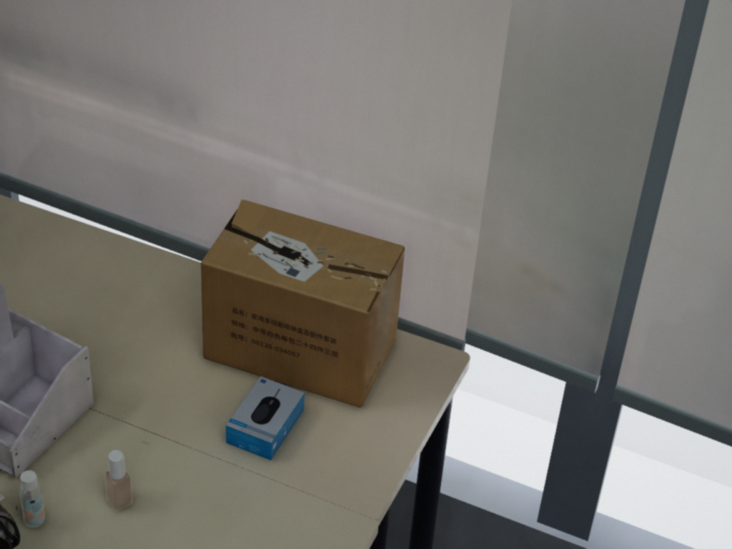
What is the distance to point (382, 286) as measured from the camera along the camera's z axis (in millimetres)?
2458

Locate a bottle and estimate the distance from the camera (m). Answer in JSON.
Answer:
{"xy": [33, 506], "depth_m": 2.315}

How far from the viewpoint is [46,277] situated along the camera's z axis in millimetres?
2751

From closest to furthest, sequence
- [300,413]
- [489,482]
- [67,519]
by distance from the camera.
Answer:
[67,519] < [300,413] < [489,482]

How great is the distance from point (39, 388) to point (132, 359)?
0.535ft

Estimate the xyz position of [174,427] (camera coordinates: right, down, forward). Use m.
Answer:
(-0.307, 0.245, 2.513)

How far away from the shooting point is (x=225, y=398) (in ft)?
8.41

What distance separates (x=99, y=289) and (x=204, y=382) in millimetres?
290

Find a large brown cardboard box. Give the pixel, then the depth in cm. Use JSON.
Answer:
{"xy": [302, 318], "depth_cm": 247.3}

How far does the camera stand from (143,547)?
2.34 m

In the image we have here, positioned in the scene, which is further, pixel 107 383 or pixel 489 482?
pixel 489 482

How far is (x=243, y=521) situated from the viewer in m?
2.38

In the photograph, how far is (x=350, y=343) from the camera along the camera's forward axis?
8.103ft

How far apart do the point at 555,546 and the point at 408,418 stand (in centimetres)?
67.9

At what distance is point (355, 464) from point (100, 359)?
475mm

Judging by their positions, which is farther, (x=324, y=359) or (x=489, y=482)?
(x=489, y=482)

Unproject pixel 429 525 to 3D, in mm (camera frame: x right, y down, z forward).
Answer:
(117, 458, 2859)

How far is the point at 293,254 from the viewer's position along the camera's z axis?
2498mm

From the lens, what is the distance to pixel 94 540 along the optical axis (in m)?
2.34
